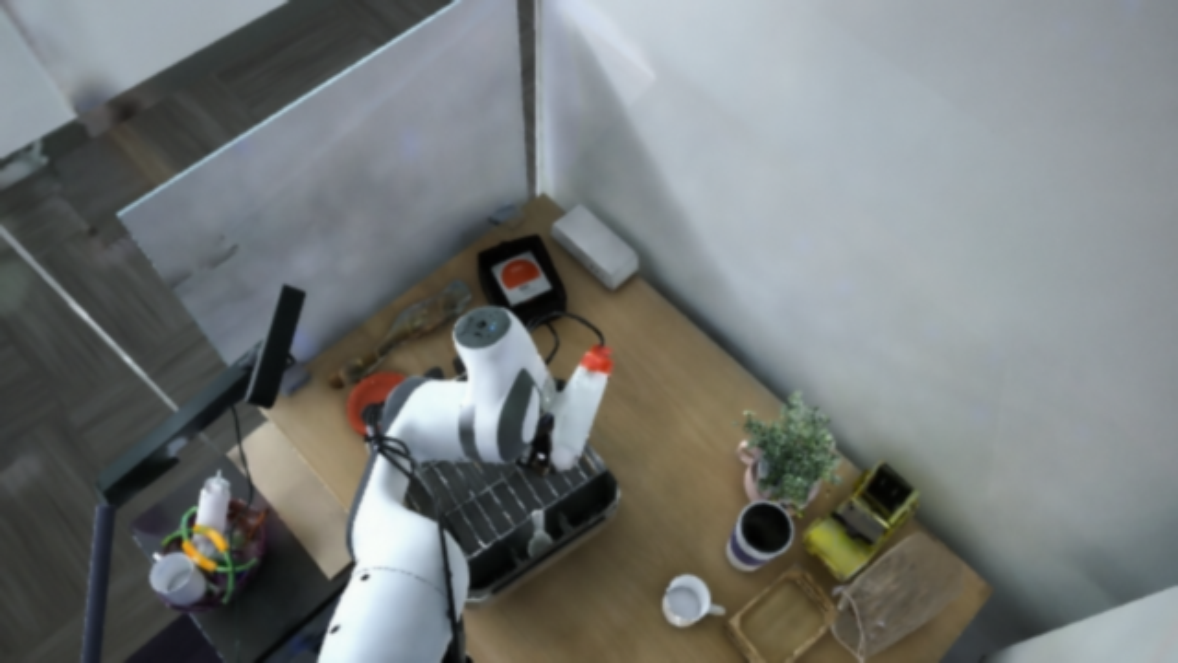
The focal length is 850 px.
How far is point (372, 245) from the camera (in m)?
1.586
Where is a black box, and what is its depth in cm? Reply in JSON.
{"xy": [553, 297], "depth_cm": 172.4}
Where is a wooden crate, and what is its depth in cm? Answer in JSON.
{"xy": [781, 619], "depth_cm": 144.9}
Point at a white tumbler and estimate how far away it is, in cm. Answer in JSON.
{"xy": [773, 535], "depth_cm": 143.2}
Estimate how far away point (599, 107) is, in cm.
154.2
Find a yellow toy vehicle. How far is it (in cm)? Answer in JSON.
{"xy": [853, 536], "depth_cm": 144.7}
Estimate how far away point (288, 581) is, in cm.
164.8
